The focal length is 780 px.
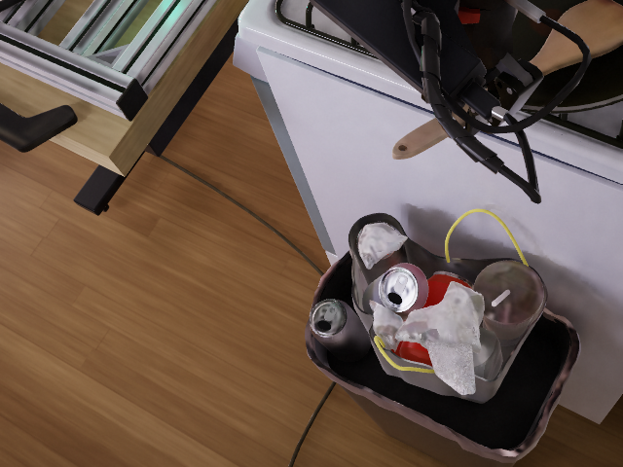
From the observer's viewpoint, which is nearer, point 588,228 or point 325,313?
point 588,228

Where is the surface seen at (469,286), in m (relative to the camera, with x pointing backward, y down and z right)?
(-0.996, 0.067, 0.201)

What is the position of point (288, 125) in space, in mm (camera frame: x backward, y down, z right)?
(-1047, -145, -31)

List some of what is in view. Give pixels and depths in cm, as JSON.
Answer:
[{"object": "drink can", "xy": [334, 316], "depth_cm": 109.3}, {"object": "used tissue", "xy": [440, 332], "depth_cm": 89.5}, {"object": "stove grate", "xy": [311, 30], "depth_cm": 86.3}]

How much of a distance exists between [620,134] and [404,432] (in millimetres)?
775

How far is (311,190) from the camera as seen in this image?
1.257m

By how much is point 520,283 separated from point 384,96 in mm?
291

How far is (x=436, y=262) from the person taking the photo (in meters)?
1.013

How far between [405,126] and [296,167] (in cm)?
35.3

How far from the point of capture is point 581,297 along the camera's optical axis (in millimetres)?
1024

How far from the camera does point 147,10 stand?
991 millimetres

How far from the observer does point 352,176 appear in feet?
3.555

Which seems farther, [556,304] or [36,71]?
[556,304]

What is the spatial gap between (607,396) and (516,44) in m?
0.781

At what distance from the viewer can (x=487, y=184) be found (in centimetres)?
89.1

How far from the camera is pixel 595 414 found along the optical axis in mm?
1460

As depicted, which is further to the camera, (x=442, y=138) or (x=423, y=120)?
(x=423, y=120)

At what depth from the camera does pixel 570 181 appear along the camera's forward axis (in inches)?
31.06
